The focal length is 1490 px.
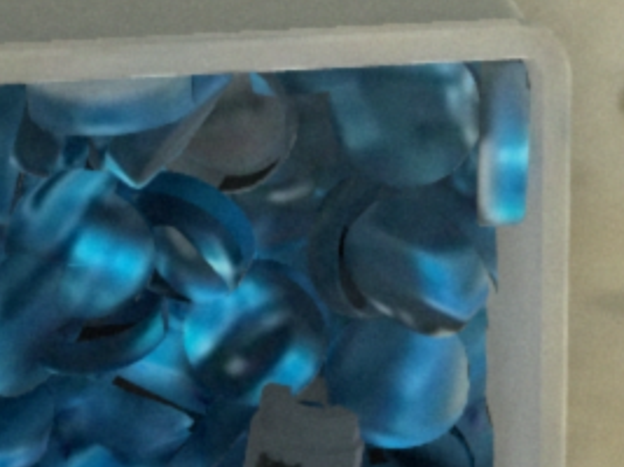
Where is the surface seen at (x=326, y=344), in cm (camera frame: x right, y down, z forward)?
(0.2, 1.2, 16.3)

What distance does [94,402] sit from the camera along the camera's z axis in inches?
6.88

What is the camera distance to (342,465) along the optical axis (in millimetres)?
160

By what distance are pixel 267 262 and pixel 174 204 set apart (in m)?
0.01

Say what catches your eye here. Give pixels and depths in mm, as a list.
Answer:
- shiny blue disc (223, 244): 156 mm

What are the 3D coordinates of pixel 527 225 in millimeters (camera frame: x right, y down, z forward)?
(21, -1, 144)

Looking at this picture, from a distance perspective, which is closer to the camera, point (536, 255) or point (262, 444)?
point (536, 255)

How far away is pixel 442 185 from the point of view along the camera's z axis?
0.527ft

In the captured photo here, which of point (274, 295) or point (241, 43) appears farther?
point (274, 295)

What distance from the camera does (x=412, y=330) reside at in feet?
0.53

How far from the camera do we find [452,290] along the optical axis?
0.15 m

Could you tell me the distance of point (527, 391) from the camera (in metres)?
0.15

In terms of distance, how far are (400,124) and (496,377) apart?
3.7cm

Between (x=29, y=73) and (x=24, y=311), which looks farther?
(x=24, y=311)

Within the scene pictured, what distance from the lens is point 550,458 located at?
147 millimetres

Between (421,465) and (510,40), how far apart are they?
5.9 cm

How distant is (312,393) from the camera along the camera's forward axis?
16.6 centimetres

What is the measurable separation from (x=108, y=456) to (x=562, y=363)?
0.06 metres
